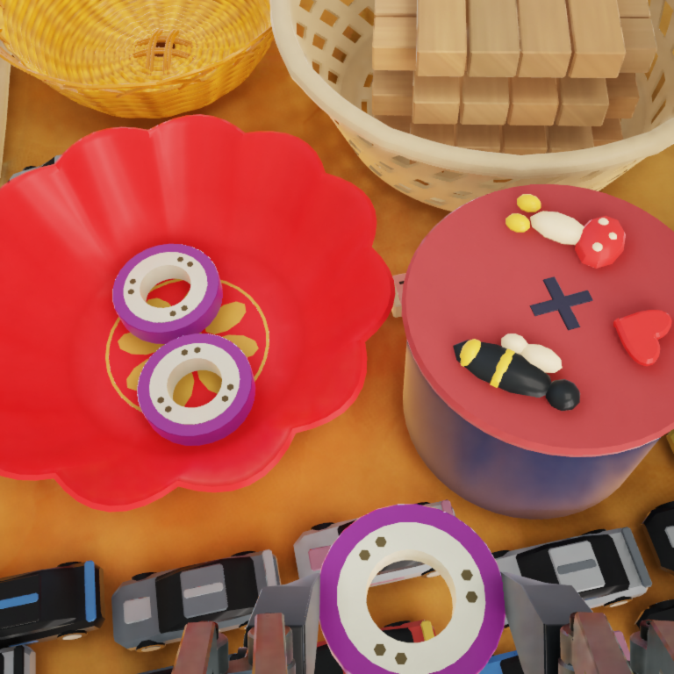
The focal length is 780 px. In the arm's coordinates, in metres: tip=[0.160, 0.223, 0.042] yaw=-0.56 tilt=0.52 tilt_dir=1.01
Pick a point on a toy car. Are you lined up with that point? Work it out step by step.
Toy car: at (46, 601)
Where the gripper would land: (401, 630)
Gap right in the image ~ -0.138 m
Gap up in the image ~ 0.010 m
Image right, in the arm's axes = (cos(yaw), sin(yaw)) = (cos(-0.56), sin(-0.56)) = (0.847, -0.531)
Image up, in the arm's axes = (-sin(yaw), cos(yaw)) = (0.531, 0.847)
Move = gap right * image right + gap up * image up = -0.138 * (0.847, -0.531) + 0.010 * (0.531, 0.847) = (-0.112, 0.082) m
Target = tip + move = (0.160, 0.223) + (-0.112, 0.082) = (0.048, 0.305) m
Length of the move = sqrt((-0.112)**2 + 0.082**2) = 0.139 m
Lined up (within 0.02 m)? 0.139 >= 0.02, so no
